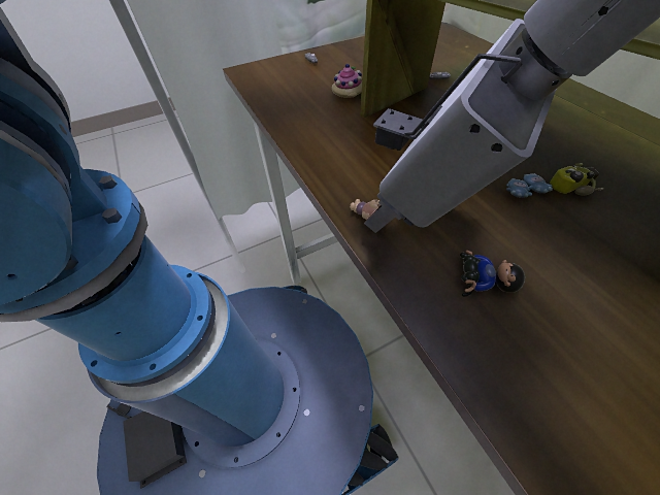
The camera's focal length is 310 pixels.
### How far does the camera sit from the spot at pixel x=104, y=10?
58.7 inches

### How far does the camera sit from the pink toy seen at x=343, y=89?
19.3 inches

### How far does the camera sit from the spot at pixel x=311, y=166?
15.7 inches

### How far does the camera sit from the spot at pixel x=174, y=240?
50.8 inches

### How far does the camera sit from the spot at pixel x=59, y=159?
7.2 inches

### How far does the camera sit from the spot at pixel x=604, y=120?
17.5 inches

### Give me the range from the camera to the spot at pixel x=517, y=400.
8.9 inches

